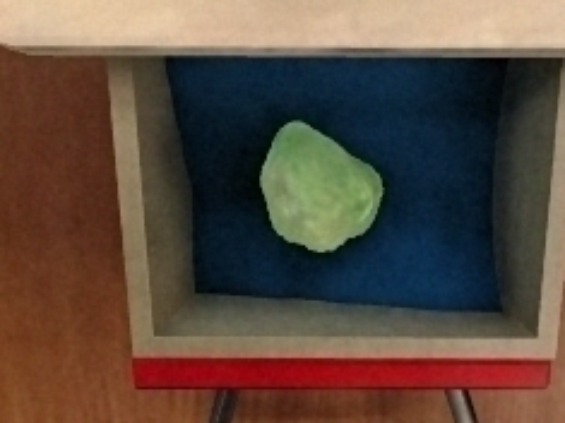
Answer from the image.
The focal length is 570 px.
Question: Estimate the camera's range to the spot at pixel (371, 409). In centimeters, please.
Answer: Maybe 23.5 centimeters.

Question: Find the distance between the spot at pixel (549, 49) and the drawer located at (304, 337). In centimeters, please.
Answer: approx 8.9 centimeters

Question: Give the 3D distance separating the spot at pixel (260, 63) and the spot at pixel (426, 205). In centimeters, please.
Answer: About 6.7 centimeters.

